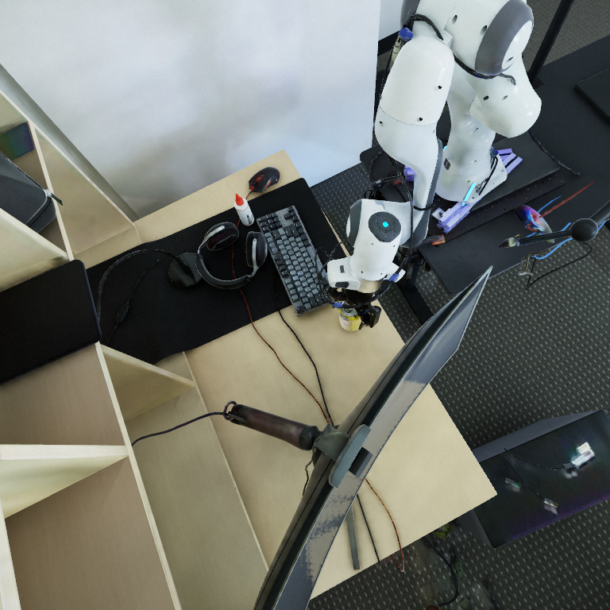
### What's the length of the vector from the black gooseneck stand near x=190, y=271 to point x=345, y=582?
1.36 metres

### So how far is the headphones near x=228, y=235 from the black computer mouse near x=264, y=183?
0.24 metres

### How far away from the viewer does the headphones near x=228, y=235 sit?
1.25 metres

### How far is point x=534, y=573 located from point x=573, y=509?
0.54 metres

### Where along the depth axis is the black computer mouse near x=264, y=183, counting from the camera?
1.36 metres

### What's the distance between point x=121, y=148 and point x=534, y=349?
1.91 metres

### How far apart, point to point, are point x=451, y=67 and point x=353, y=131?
1.46 metres

